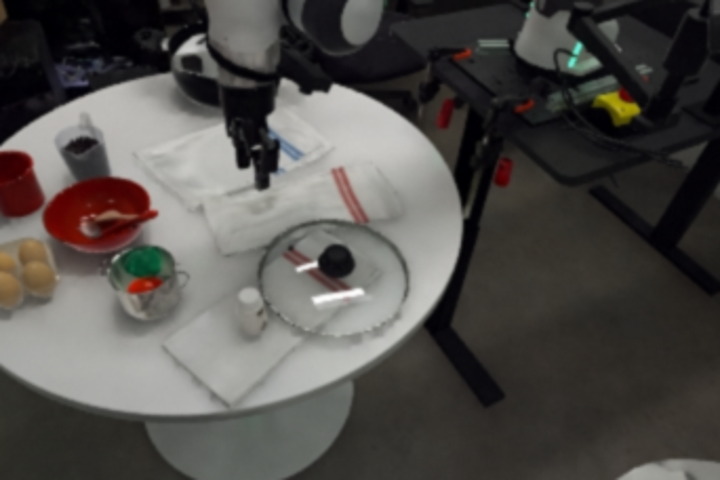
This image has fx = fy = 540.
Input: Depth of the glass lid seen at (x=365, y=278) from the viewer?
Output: Around 0.849 m.
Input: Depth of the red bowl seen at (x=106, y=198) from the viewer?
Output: Around 0.943 m.
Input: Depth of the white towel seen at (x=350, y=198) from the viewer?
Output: Around 1.015 m.
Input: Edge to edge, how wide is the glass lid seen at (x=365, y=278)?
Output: Around 0.244 m.
